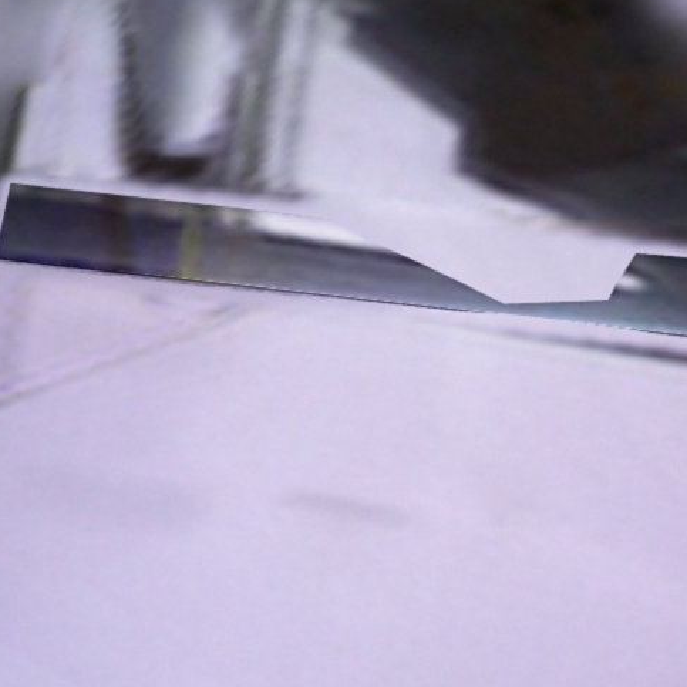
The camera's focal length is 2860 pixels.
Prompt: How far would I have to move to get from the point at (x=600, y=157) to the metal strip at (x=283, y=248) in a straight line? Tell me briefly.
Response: Straight line: 8.0 cm.

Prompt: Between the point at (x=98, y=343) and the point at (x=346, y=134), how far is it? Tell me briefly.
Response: Straight line: 8.0 cm.

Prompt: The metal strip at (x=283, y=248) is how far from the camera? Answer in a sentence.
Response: It's about 69.1 cm away.

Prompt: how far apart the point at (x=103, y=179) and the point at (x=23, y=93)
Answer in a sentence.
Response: My estimate is 3.2 cm.

